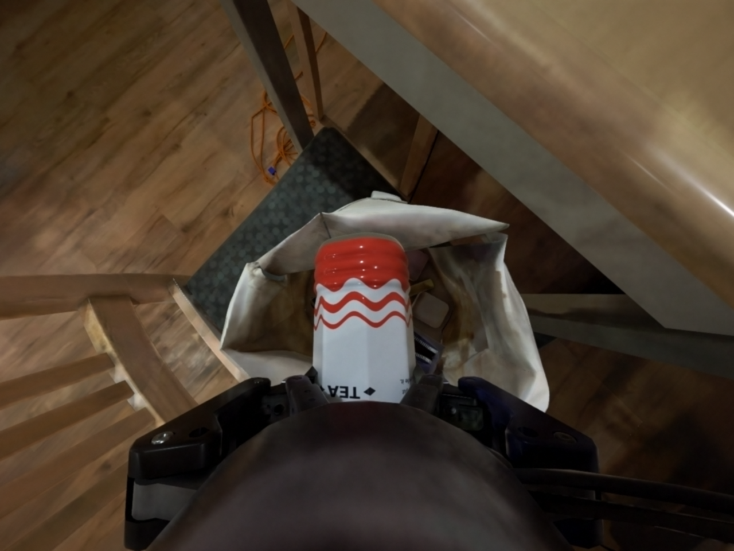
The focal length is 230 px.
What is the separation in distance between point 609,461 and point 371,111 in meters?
1.545

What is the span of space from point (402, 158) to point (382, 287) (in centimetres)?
91.3

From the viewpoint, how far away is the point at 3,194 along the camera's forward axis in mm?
914

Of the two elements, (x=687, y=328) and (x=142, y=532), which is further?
(x=687, y=328)

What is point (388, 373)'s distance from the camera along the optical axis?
12.7 centimetres

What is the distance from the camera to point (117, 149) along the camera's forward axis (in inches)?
36.44

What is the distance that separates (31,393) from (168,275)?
0.246m

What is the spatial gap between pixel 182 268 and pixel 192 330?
0.236 metres

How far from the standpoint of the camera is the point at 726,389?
83.3cm

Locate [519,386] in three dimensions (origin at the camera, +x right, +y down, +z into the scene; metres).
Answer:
(0.123, 0.090, 0.190)

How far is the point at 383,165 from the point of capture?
2.991 feet

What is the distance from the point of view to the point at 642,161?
0.117 meters

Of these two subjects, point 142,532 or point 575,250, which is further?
point 575,250

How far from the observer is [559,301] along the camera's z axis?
1.168ft

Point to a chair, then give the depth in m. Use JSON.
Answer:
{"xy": [301, 43], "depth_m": 0.622}

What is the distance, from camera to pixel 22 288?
0.882ft

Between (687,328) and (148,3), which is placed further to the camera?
(148,3)

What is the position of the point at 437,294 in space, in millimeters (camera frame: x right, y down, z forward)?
(123, 32, 408)
